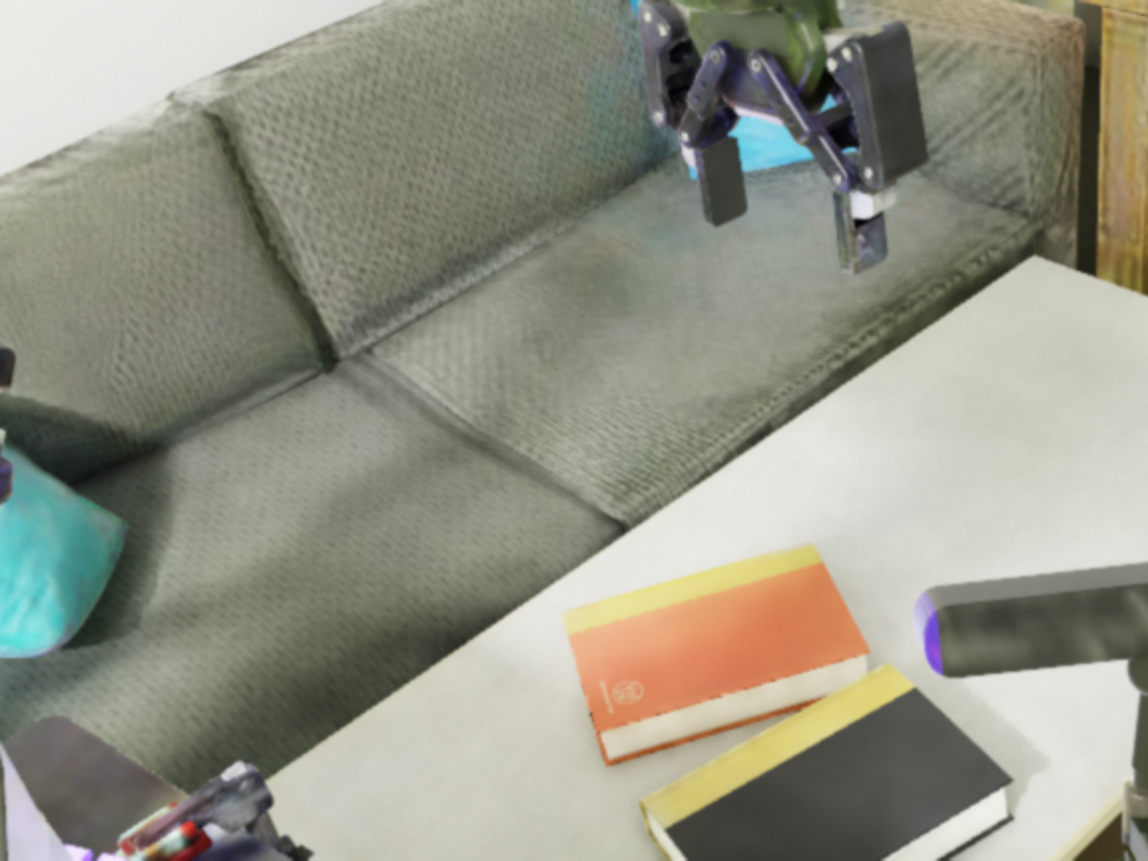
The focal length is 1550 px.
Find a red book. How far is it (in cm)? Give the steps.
Position in the image: (634, 654)
Opposite edges: (582, 689), (848, 610)
Span in the image = sqrt((848 - 582)^2 + (689 - 610)^2) = 277 px
Physical span: about 24.2 cm
Depth = focal length * physical span / span in the image = 1550 * 24.2 / 277 = 135.4 cm
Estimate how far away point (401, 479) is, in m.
1.771
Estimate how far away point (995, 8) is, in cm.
203.3
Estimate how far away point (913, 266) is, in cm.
198.5
